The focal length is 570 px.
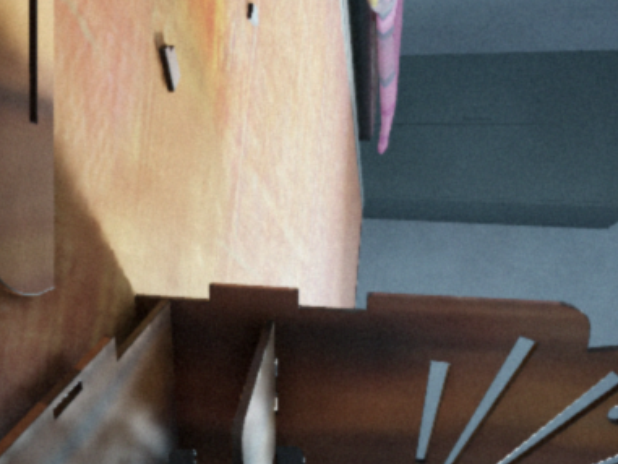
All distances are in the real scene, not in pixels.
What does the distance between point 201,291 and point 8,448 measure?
17.6 centimetres

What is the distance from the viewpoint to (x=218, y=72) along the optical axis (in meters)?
0.295

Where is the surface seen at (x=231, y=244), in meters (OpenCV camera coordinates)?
(-0.047, 0.007, 0.337)

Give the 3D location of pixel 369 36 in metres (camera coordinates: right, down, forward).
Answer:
(0.120, -0.416, 1.282)

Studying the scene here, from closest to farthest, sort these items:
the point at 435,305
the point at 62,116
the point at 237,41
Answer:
the point at 62,116
the point at 435,305
the point at 237,41

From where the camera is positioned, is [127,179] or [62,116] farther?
[127,179]

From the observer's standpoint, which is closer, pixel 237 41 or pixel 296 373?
pixel 296 373

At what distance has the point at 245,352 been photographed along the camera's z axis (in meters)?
0.205

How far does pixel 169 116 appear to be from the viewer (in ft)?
0.760

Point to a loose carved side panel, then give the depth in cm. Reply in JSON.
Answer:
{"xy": [2, 98], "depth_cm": 12.2}

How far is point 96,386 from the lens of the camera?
14.8 centimetres

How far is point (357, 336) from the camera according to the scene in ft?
0.650

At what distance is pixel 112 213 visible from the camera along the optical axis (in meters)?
0.185

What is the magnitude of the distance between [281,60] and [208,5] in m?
0.188

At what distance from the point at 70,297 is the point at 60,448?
4.6 centimetres

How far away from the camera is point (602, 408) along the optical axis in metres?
0.199

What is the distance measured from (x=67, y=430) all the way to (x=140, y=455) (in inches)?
2.15

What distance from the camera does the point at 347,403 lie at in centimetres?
20.7
